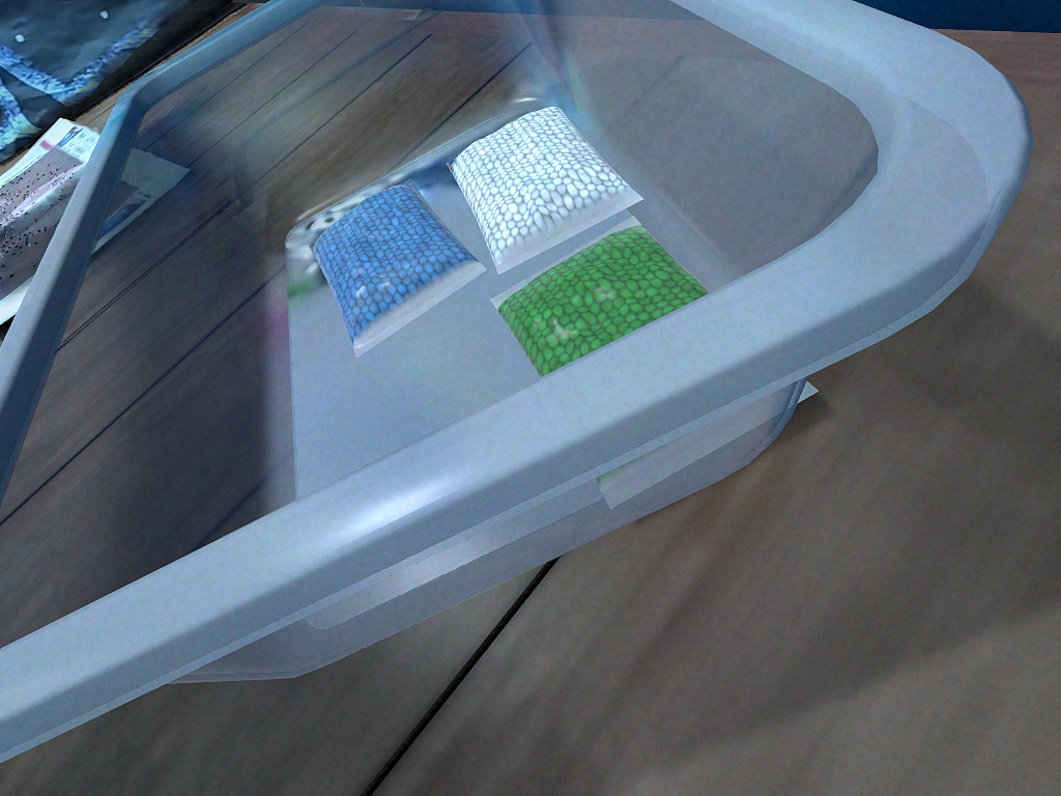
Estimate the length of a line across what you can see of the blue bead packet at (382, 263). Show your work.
True span ≈ 4.1 cm
Endpoints: (334, 296), (443, 222)
Span in the image = √((443 − 334)² + (296 − 222)²) = 132 px
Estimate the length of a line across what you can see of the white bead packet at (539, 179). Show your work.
True span ≈ 4.1 cm
Endpoints: (474, 214), (595, 151)
Span in the image = √((595 − 474)² + (214 − 151)²) = 136 px
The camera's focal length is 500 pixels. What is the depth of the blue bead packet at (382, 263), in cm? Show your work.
Distance = focal length × true span / span in the image = 500 × 4.1 / 132 = 15.5 cm
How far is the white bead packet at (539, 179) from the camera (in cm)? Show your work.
Distance = focal length × true span / span in the image = 500 × 4.1 / 136 = 15.1 cm
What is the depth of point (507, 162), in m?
0.156
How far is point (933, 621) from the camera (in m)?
0.078
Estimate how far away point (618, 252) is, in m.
0.121
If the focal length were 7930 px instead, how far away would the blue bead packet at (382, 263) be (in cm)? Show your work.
Distance = focal length × true span / span in the image = 7930 × 4.1 / 132 = 246.3 cm
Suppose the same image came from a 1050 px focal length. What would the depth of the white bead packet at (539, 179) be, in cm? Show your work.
Distance = focal length × true span / span in the image = 1050 × 4.1 / 136 = 31.7 cm
